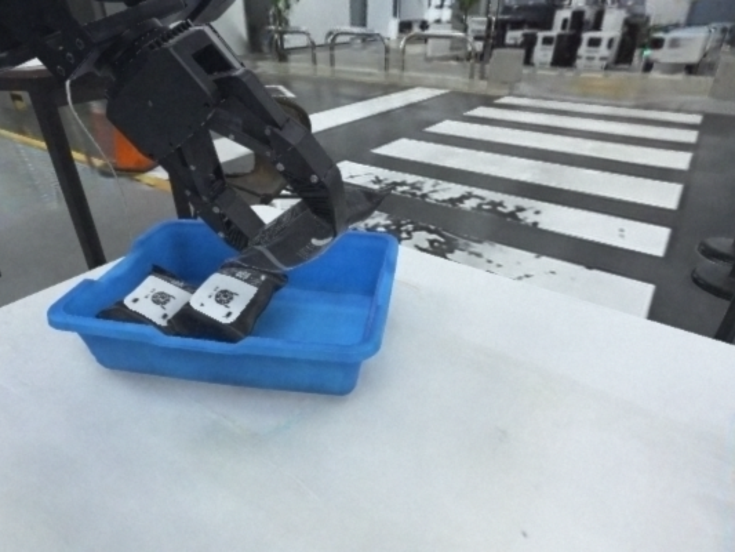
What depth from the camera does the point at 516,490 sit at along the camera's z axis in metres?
0.359

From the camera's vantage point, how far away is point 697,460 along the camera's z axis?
15.23 inches

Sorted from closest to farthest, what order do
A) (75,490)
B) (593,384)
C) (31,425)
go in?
(75,490) < (31,425) < (593,384)

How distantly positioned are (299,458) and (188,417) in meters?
0.117

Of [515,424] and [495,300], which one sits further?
[495,300]

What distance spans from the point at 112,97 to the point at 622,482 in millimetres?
464

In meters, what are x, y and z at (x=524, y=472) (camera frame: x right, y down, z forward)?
(0.127, 0.159, 0.373)

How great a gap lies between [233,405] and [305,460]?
96 millimetres

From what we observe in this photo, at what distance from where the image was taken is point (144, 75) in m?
0.269

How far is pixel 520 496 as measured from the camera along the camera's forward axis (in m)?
0.355

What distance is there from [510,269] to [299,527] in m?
2.000

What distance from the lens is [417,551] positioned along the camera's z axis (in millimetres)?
317

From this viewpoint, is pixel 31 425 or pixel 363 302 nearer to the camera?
pixel 31 425

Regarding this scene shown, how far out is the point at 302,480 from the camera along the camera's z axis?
1.187ft

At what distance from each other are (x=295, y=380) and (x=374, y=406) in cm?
7.8

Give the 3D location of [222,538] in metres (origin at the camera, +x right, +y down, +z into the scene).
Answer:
(-0.103, 0.187, 0.321)

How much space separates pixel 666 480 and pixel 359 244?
0.380 m

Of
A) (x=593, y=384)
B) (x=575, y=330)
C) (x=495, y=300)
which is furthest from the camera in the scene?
(x=495, y=300)

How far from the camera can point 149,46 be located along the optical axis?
25.9 cm

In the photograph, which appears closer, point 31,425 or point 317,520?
point 317,520

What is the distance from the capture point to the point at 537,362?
19.25 inches

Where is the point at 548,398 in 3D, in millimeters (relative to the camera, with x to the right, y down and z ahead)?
(173, 117, 444)

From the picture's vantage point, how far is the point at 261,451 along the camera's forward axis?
1.262ft
